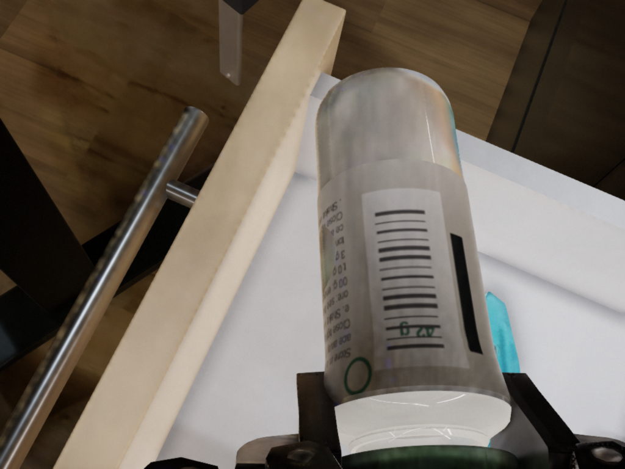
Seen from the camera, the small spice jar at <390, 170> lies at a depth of 16.4 centimeters.
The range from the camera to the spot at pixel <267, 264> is 33.7 centimeters.
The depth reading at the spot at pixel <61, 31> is 120.1 centimeters.
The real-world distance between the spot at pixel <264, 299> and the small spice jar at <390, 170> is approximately 17.8 centimeters.
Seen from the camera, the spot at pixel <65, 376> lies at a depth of 27.1 centimeters.
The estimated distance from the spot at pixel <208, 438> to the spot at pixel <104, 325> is 77.6 centimeters.
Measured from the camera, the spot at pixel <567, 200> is 28.3 centimeters away.
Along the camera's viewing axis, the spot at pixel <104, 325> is 104.0 centimeters out.
